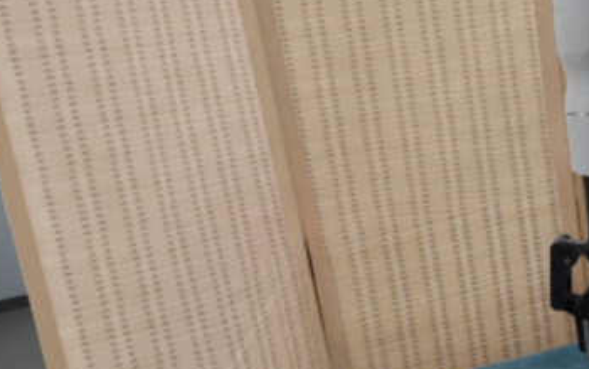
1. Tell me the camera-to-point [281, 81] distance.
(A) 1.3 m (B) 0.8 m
(A) 1.3 m
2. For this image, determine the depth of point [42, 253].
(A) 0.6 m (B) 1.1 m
(B) 1.1 m
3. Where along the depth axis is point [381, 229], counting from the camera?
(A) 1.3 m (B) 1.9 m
(A) 1.3 m
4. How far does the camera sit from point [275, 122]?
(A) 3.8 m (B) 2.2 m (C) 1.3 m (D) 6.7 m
(C) 1.3 m
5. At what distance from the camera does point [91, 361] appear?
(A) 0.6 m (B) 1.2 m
(B) 1.2 m
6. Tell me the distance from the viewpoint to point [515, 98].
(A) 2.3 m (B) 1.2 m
(B) 1.2 m
